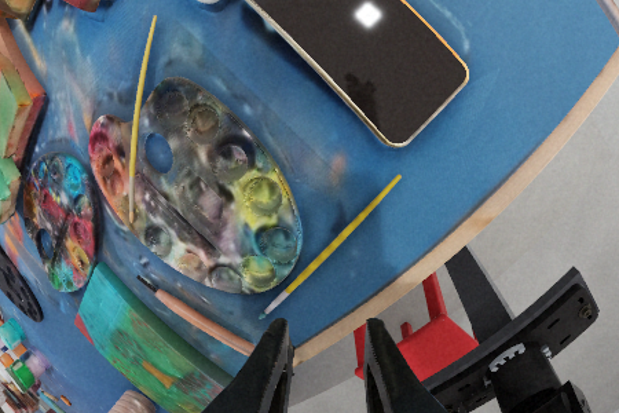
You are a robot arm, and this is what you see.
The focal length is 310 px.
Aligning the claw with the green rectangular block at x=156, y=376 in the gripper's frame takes 21.1cm to the left and 25.2cm down.
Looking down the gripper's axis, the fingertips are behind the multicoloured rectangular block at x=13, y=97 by 13.6cm.
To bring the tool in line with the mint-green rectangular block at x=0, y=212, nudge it left.
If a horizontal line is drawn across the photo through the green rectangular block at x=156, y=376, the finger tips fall above it.
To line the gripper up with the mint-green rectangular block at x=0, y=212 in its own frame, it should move 36.6cm to the left and 3.6cm down.
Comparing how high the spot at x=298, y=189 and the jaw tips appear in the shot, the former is higher.
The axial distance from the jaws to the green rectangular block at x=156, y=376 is 8.3cm.
